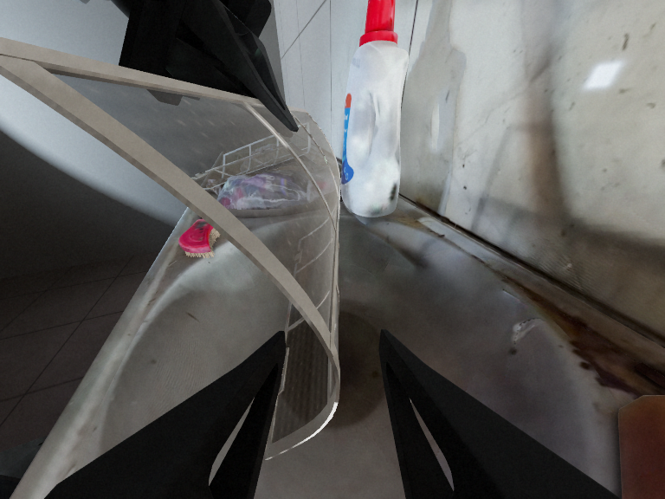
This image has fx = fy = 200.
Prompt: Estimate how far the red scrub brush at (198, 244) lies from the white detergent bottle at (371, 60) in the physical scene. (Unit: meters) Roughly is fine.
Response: 0.40

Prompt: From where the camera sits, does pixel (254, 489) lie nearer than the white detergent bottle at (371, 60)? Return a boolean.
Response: true

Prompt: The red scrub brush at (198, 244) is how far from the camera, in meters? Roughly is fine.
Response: 0.32

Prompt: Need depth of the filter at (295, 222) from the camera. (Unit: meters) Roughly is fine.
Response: 0.09

